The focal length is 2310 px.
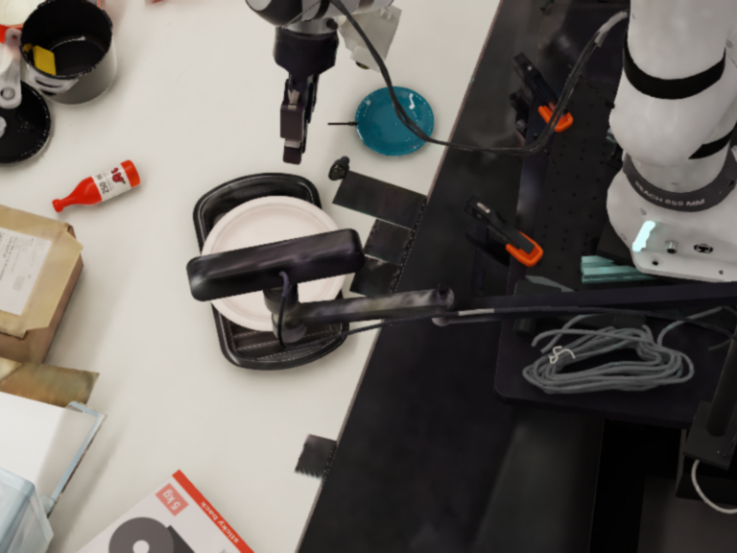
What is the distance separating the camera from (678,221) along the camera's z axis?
2.668 metres

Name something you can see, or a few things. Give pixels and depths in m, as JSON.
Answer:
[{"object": "brown cardboard box", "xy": [8, 302], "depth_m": 2.642}, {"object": "black pot", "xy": [69, 22], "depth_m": 2.907}, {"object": "red sauce bottle", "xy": [121, 173], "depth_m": 2.811}]

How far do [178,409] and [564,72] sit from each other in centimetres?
66.0

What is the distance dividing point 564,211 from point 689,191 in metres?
0.232

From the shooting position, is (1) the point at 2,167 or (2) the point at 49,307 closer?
(2) the point at 49,307

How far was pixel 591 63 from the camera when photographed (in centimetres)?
292.3

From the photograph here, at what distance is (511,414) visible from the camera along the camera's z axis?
3.536m

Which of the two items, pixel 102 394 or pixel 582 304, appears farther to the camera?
pixel 102 394

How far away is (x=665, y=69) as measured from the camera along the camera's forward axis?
2.375 meters

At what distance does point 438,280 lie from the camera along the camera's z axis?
3.633m

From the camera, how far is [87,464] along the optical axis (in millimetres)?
2688

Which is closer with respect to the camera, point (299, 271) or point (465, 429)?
point (299, 271)

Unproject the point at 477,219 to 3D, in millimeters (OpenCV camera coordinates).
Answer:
(133, -70, 2811)

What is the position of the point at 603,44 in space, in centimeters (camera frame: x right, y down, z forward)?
(29.9, -29.5, 293.5)

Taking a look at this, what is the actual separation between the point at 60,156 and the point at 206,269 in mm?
671

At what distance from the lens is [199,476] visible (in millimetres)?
2680

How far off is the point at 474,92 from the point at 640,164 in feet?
3.854

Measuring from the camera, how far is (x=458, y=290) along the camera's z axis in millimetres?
3626
